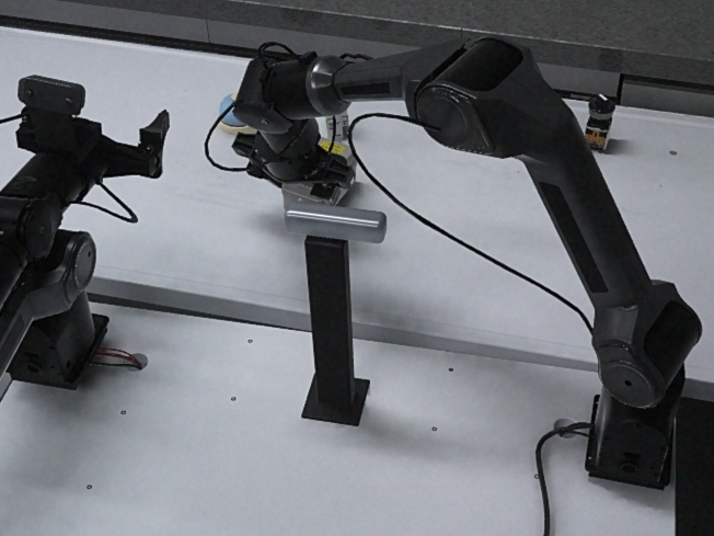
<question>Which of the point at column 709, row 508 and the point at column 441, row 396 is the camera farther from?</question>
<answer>the point at column 709, row 508</answer>
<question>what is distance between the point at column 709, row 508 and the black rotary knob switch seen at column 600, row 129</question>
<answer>85.7 cm</answer>
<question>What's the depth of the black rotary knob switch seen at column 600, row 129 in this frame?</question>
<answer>136.8 cm</answer>
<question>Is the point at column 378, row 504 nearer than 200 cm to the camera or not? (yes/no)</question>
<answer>yes</answer>
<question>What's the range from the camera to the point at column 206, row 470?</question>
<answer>107.7 cm</answer>
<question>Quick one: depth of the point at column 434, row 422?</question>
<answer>111.0 cm</answer>
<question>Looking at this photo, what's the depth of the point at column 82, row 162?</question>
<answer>107.5 cm</answer>
